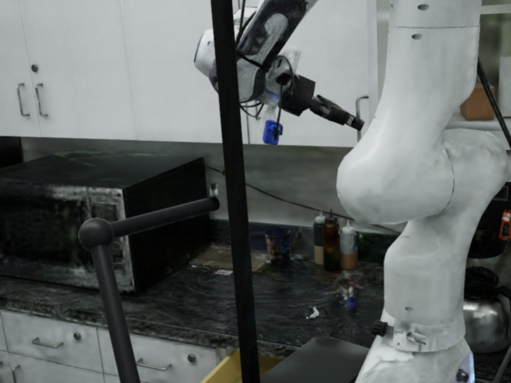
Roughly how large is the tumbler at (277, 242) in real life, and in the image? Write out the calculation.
True size ≈ 13.5 cm
Edges: (277, 227), (277, 266)
Size in the image = 266 - 227 = 39 px
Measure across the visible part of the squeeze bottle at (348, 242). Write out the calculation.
True size ≈ 16.4 cm
Edges: (348, 220), (349, 269)
Size in the image = √((349 - 348)² + (269 - 220)²) = 49 px
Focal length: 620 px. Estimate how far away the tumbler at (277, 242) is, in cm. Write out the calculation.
Depth = focal length × true size / size in the image = 620 × 13.5 / 39 = 214.6 cm
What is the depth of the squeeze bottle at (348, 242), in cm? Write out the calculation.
Depth = focal length × true size / size in the image = 620 × 16.4 / 49 = 207.5 cm
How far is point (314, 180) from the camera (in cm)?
209.1
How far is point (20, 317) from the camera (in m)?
1.96
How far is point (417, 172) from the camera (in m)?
0.75
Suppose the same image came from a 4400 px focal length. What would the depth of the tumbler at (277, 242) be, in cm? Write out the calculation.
Depth = focal length × true size / size in the image = 4400 × 13.5 / 39 = 1523.1 cm
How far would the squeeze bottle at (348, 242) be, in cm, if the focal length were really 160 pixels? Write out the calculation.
Depth = focal length × true size / size in the image = 160 × 16.4 / 49 = 53.6 cm
